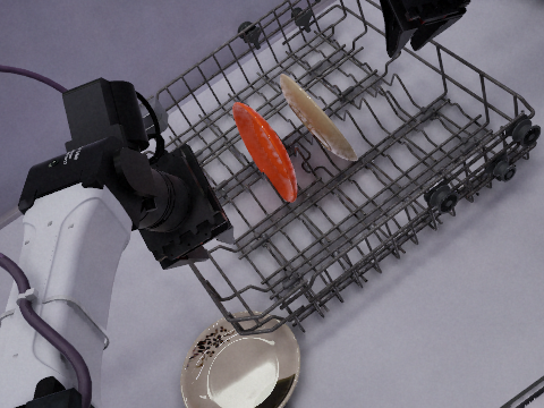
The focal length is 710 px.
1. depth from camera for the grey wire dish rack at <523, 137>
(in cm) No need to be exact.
80 centimeters.
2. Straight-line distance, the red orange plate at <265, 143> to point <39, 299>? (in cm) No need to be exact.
58 centimeters.
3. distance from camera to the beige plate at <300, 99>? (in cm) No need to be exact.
89 centimeters.
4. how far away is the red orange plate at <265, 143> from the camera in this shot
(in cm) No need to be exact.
97 centimeters.
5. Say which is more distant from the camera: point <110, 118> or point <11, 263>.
Point <110, 118>.
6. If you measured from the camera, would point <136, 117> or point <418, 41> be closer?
Point <136, 117>.
